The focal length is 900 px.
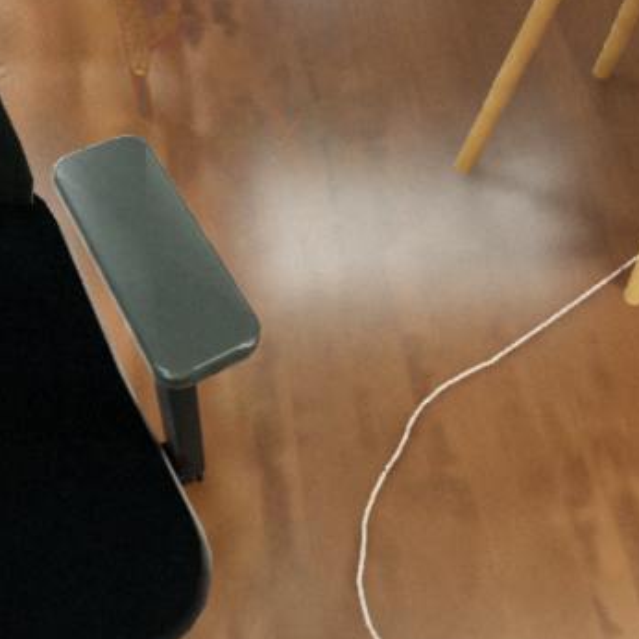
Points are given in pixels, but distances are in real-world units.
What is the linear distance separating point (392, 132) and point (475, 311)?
0.468 meters

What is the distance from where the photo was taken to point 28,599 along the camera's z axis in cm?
79.6

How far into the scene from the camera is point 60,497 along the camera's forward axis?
85.1 cm

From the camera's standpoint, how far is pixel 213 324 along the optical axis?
24.22 inches

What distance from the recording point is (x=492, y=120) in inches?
68.10

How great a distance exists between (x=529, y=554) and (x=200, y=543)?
0.711m

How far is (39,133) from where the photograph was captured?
73.88 inches

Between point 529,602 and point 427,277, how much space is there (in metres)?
0.623

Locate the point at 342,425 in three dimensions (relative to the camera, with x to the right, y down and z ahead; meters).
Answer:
(0.038, 0.179, 1.502)

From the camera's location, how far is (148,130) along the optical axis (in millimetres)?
1890

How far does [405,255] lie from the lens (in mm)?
1716

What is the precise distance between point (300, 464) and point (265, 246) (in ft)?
1.511

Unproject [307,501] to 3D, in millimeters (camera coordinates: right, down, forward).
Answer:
(-19, 291, 1420)

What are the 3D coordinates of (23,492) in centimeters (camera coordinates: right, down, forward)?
(-28.6, 16.7, 85.3)

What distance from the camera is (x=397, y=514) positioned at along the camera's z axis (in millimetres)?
1412

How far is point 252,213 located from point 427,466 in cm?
61.8

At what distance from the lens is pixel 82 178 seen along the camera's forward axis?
70.7cm
